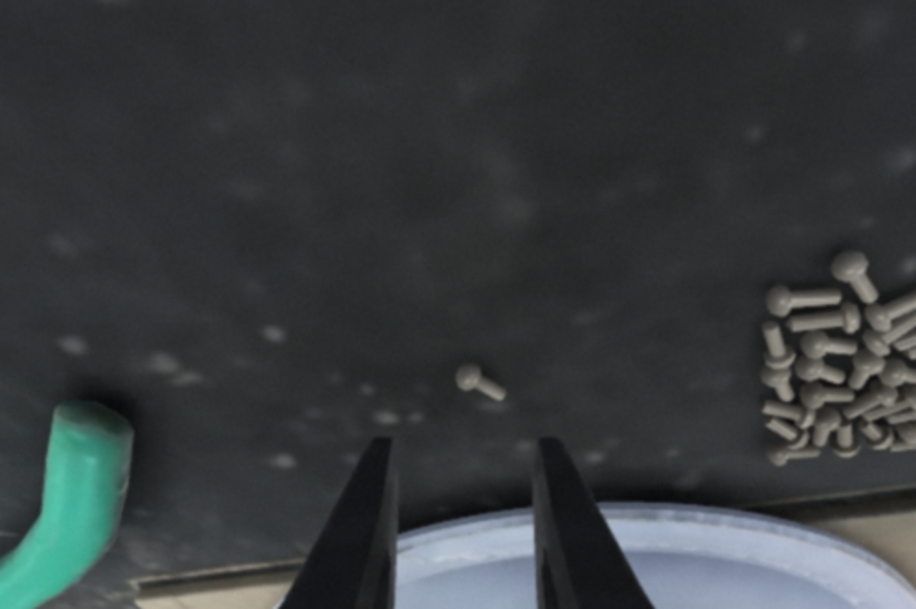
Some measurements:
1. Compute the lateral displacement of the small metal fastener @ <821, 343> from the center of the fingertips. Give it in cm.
right: 5 centimetres
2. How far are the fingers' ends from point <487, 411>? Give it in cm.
2 centimetres
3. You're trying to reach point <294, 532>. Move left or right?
left
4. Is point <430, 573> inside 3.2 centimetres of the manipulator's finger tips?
nope
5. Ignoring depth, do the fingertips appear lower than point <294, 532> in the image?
nope
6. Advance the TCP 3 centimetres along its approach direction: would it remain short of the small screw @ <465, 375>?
nope
